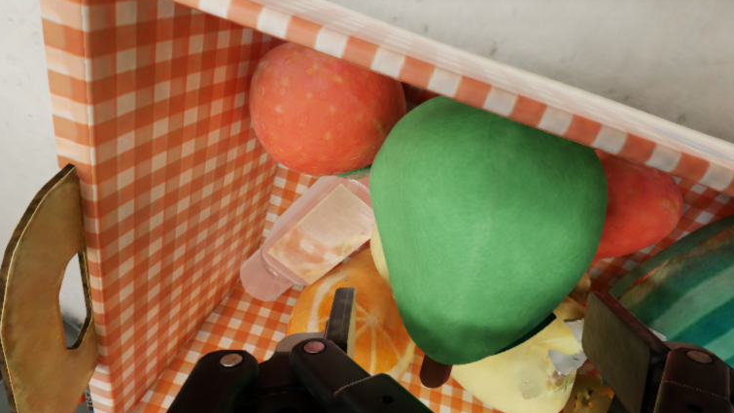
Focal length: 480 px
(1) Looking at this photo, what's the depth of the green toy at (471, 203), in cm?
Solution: about 10.7 cm
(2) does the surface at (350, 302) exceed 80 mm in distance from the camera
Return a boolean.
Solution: true
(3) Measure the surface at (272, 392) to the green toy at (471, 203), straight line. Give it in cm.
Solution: about 6.1 cm
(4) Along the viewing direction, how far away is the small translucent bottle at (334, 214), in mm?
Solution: about 190 mm
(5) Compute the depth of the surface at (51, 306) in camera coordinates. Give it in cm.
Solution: about 11.6 cm
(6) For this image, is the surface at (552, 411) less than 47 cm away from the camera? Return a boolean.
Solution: true
